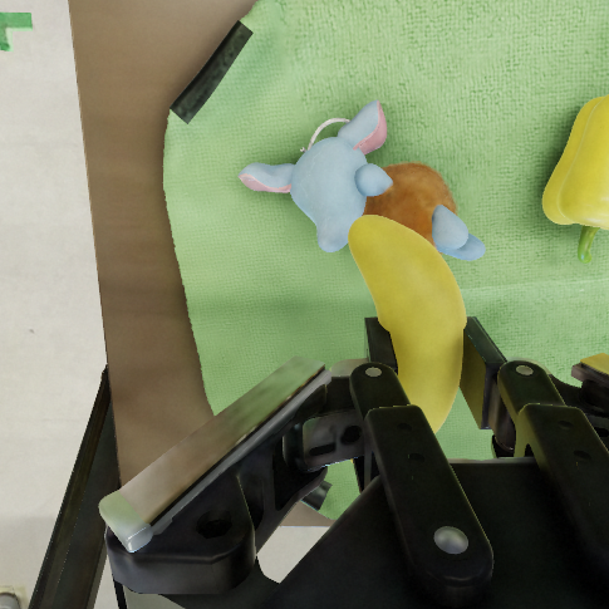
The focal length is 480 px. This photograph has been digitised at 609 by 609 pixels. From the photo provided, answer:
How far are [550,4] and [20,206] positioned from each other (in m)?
1.01

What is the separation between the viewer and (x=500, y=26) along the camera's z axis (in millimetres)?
199

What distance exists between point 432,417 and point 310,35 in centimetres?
16.8

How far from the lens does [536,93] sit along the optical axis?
0.685 feet

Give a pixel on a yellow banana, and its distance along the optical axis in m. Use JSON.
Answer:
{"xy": [387, 247], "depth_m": 0.145}

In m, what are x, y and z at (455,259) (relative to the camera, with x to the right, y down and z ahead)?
(0.081, -0.025, 0.241)

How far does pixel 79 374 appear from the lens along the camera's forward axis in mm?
1106

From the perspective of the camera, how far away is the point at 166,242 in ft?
0.81

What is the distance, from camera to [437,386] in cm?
15.1

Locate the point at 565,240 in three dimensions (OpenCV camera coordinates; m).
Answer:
(0.138, -0.035, 0.235)

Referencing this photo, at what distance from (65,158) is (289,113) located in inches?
33.50

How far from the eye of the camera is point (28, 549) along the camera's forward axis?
1312mm

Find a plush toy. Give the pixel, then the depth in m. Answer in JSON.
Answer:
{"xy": [414, 192], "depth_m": 0.191}

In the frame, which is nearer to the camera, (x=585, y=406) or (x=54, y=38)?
(x=585, y=406)

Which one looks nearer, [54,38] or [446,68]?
[446,68]

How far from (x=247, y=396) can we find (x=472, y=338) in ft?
0.25

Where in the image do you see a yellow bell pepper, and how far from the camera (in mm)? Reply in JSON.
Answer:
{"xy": [590, 178], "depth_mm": 186}

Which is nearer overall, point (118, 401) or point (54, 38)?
point (118, 401)

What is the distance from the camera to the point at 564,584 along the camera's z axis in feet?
0.22

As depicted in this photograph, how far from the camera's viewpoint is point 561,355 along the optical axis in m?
0.26
